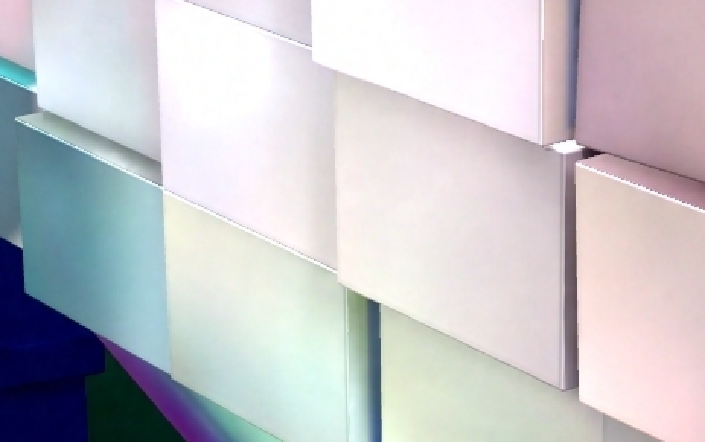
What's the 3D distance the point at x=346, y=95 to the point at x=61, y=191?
about 12.4 centimeters
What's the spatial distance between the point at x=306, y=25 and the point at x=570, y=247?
about 7.8 centimeters
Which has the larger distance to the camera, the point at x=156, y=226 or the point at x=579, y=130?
the point at x=156, y=226
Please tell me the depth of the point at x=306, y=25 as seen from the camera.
about 49.1 centimeters
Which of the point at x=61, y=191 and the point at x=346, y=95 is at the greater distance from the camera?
the point at x=61, y=191
